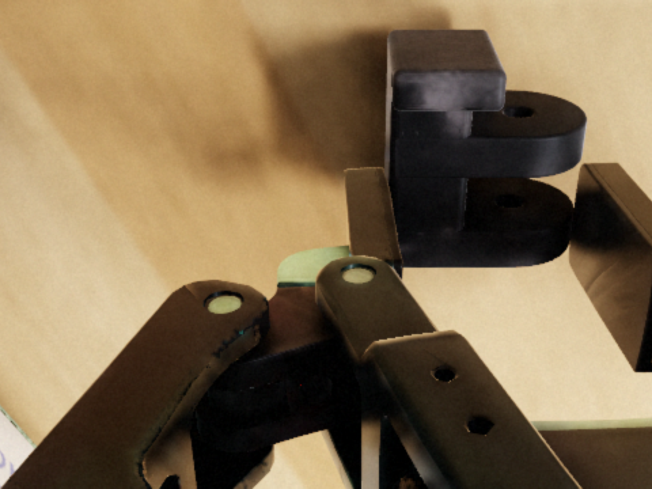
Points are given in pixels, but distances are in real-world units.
the spot at (194,326) to the spot at (105,416) dist:
1.9cm
the spot at (486,127) ↔ the spot at (279,319) distance:
5.7cm
point-to-point distance the spot at (580,19)–the spot at (16,368):
14.8cm
the spot at (486,127) camera depth:
15.9cm
shallower of the spot at (279,319) and the spot at (16,368):
The spot at (279,319)
the spot at (105,416) z distance from camera:
10.0cm
closest between the spot at (580,19) and the spot at (194,326):
The spot at (194,326)
